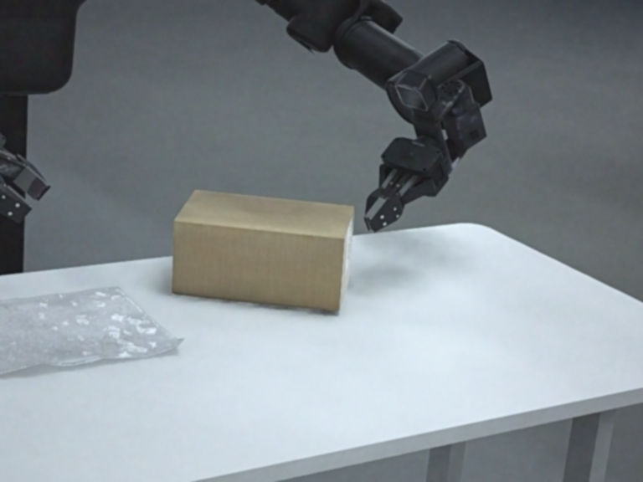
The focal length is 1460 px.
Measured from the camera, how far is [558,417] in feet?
5.570

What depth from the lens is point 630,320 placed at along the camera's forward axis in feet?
6.503

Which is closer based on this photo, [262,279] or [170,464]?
[170,464]

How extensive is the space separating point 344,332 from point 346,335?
0.036 feet

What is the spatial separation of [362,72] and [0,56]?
21.15 inches

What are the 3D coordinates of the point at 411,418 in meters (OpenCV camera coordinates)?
(0.100, 0.197, 1.617)

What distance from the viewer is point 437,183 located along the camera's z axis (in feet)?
6.529

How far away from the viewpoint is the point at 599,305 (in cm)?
202.7

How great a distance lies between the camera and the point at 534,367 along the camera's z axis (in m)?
1.790

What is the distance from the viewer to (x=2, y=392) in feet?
5.192

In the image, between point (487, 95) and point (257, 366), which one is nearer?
point (257, 366)

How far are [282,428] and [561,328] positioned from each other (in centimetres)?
51.8

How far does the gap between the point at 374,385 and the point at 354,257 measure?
0.453 metres

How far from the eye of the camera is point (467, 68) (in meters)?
2.062

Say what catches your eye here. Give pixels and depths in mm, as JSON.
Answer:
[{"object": "bubble wrap", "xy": [59, 336], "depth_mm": 1733}, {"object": "brown cardboard carton", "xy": [298, 270], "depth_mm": 1876}]

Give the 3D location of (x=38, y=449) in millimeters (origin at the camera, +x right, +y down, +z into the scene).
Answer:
(-285, 210, 1465)

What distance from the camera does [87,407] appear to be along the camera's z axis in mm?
1567
